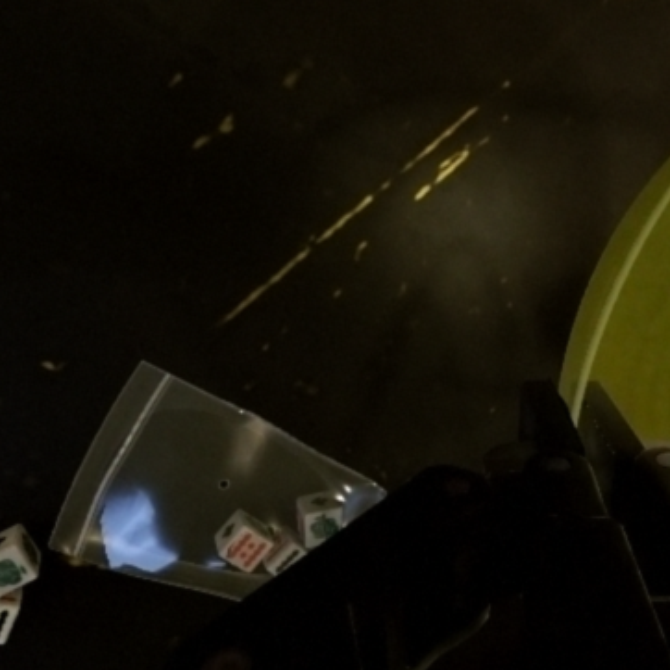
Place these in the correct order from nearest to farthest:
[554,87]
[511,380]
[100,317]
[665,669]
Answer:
[665,669] → [100,317] → [554,87] → [511,380]

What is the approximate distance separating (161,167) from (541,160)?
0.15 metres

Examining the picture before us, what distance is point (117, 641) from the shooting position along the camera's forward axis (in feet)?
0.98

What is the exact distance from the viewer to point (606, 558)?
3.47 inches

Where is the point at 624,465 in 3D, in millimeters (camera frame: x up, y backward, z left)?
(-25, -126, -54)

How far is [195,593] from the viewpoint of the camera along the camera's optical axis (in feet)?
1.00

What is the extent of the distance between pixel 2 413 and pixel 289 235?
117 mm

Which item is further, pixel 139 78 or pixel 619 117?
pixel 619 117

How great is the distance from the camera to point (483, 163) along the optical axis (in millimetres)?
286

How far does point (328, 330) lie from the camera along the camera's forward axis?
11.33 inches

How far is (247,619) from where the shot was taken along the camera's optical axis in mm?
91

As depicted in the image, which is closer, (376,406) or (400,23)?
(400,23)

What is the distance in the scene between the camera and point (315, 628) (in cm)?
8.7

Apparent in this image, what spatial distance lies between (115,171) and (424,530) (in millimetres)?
190

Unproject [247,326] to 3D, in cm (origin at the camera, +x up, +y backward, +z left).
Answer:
(0.3, -27.8, 3.2)

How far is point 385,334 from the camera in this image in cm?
29.5

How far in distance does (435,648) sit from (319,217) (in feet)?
0.62
